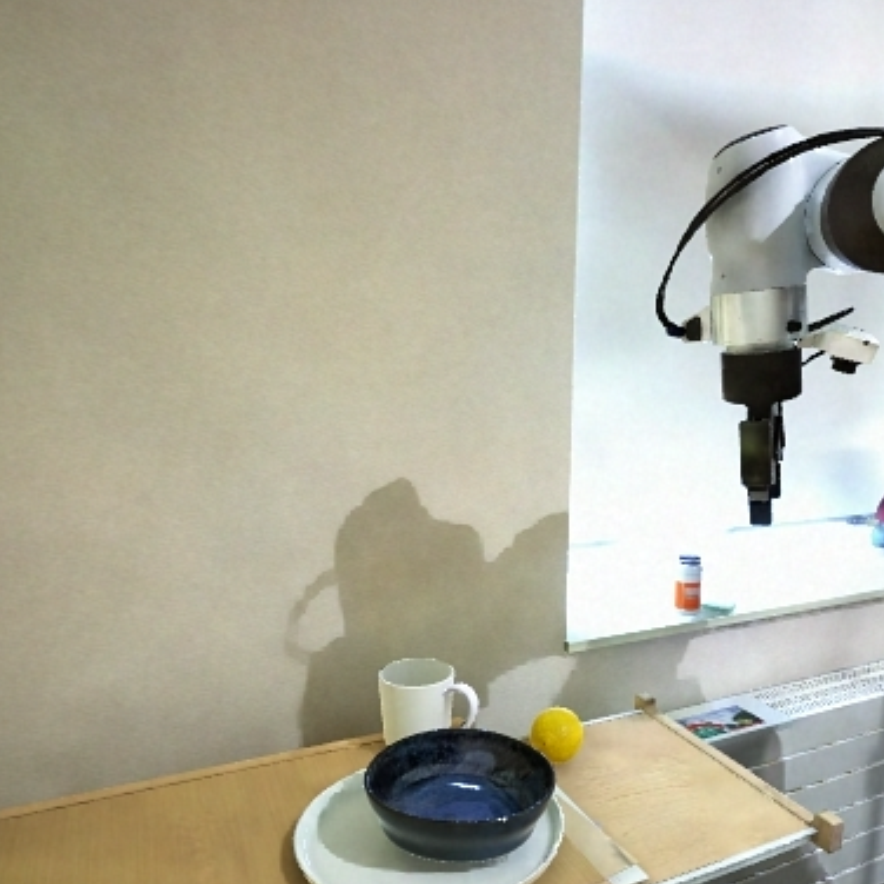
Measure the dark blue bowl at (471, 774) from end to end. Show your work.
True span: about 17.3 cm
Edges: (367, 794), (551, 794)
Span in the image = 551 - 367 = 184 px
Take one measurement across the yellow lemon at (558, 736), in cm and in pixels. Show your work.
True span: about 6.7 cm
Edges: (538, 716), (575, 753)
Span in the image = sqrt((575 - 538)^2 + (753 - 716)^2) = 52 px
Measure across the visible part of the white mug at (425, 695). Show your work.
True span: about 10.7 cm
Edges: (381, 705), (467, 686)
Span in the image = sqrt((467 - 381)^2 + (705 - 686)^2) = 88 px
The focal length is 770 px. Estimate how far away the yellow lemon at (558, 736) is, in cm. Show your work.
Distance from the camera = focal length * true span / span in the image = 770 * 6.7 / 52 = 99.2 cm
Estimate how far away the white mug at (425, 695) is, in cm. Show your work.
Distance from the camera = focal length * true span / span in the image = 770 * 10.7 / 88 = 93.6 cm
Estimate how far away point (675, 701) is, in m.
1.367
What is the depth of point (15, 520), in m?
0.835
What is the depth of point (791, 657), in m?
1.492
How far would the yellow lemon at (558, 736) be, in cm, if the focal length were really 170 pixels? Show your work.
Distance from the camera = focal length * true span / span in the image = 170 * 6.7 / 52 = 21.9 cm
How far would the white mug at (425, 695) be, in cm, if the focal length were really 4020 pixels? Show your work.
Distance from the camera = focal length * true span / span in the image = 4020 * 10.7 / 88 = 488.8 cm
